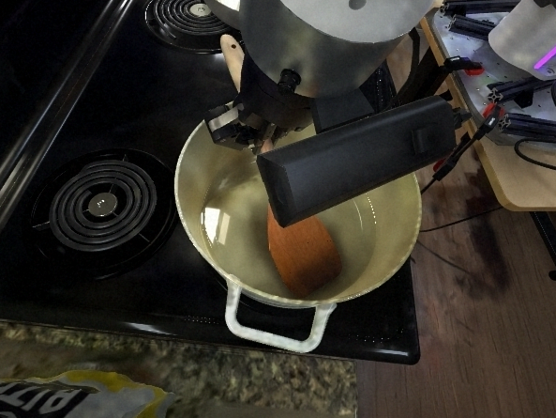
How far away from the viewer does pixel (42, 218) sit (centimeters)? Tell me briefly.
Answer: The depth is 36.6 centimetres.
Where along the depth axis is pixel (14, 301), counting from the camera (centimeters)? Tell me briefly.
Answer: Around 30.9 centimetres.
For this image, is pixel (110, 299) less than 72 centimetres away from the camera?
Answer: yes
